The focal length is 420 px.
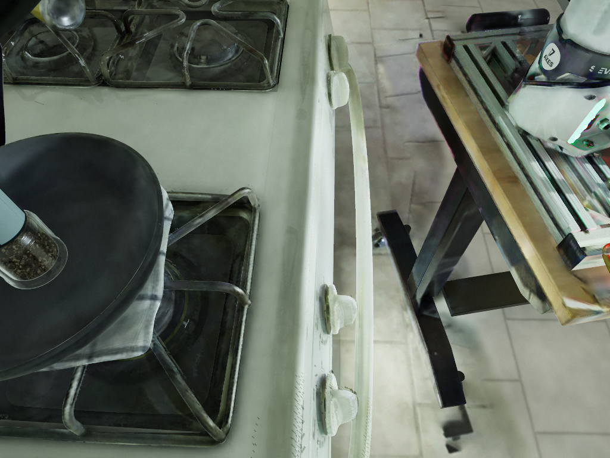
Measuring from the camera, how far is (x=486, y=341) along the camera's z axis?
4.140 ft

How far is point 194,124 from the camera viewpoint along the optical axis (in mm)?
484

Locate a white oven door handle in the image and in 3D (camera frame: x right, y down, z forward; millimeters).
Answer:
(363, 395), at (61, 173, 436)

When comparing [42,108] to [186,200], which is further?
[42,108]

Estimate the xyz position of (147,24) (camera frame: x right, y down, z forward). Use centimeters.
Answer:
(-22.8, -29.6, 60.7)

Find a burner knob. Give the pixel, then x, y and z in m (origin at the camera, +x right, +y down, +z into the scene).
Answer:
[330, 418], at (0.022, 0.157, 0.349)

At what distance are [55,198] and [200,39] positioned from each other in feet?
1.05

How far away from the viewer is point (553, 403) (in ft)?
3.81

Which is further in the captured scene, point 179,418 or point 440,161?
point 440,161

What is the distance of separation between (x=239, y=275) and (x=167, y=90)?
0.28 meters

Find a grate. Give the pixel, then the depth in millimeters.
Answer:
(179, 382), 289 millimeters

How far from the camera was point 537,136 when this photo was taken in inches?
25.55

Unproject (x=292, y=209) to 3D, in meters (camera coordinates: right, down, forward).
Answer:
(-0.012, -0.019, 0.410)

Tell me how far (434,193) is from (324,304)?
1.27 meters

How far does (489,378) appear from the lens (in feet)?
3.94

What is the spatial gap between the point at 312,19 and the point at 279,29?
59mm

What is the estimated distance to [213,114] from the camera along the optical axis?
1.618ft

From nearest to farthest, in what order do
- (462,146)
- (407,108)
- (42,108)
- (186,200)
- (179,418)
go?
(179,418) → (186,200) → (42,108) → (462,146) → (407,108)

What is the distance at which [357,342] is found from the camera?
474mm

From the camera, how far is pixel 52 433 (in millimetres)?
300
